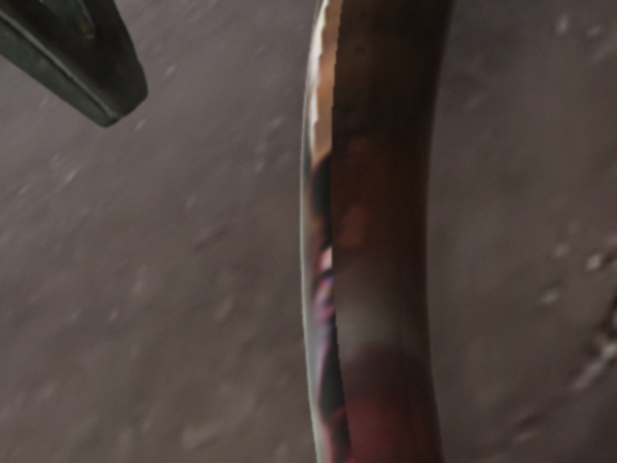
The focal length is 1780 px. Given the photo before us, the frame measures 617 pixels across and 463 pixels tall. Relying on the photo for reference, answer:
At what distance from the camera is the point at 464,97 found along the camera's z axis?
38.0cm

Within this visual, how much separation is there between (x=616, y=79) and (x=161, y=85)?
6.17 inches

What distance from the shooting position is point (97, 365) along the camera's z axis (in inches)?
15.88

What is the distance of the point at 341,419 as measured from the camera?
269 millimetres

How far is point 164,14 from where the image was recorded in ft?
1.664

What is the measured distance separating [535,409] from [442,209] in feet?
0.202

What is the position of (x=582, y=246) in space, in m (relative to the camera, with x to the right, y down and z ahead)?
(0.051, 0.003, 0.330)

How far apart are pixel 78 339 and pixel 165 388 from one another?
42 mm

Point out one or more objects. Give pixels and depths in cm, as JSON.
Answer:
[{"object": "curved brown handlebar", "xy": [359, 175], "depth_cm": 30.7}]

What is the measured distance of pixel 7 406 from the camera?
1.367 feet

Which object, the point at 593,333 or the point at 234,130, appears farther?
the point at 234,130

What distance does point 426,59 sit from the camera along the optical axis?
333 millimetres

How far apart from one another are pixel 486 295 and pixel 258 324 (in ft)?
0.192

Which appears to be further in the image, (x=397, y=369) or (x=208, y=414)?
(x=208, y=414)

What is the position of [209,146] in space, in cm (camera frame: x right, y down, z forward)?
(-2.4, -2.1, 43.5)

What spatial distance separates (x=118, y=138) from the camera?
0.470m

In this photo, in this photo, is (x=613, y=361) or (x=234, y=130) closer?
(x=613, y=361)

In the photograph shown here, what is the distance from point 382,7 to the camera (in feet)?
1.101
